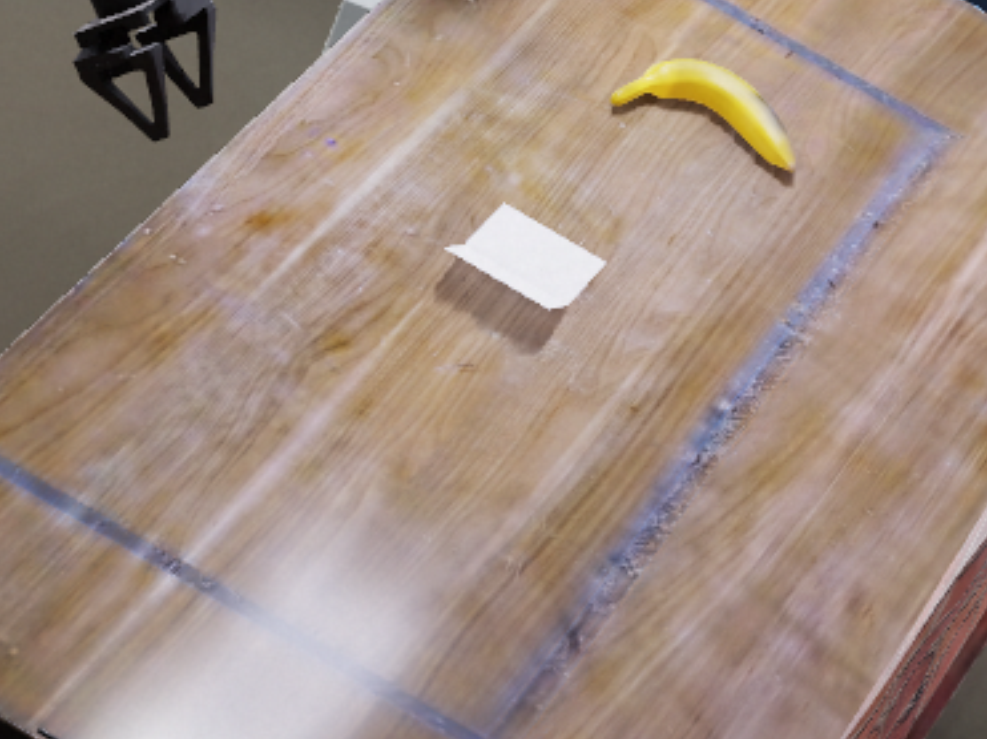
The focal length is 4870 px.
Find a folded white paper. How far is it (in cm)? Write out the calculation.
Position in the image: (512, 256)
Edges: (480, 228), (582, 288)
Span in the image = √((582 − 480)² + (288 − 228)²) = 118 px
True span ≈ 10.0 cm
Distance = focal length × true span / span in the image = 4870 × 10.0 / 118 = 412.7 cm
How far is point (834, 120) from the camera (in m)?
4.396
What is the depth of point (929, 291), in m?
4.245
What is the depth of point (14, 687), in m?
3.464
